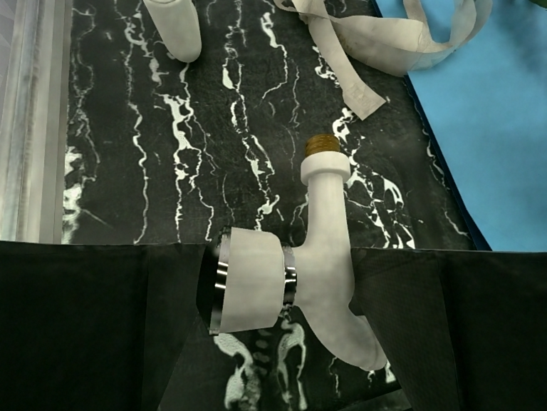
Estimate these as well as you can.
What is the Euclidean distance from the gripper fingertips to the cream ribbon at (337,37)? Reply in plain English.
Straight-line range from the fingertips to the cream ribbon: 232 millimeters.

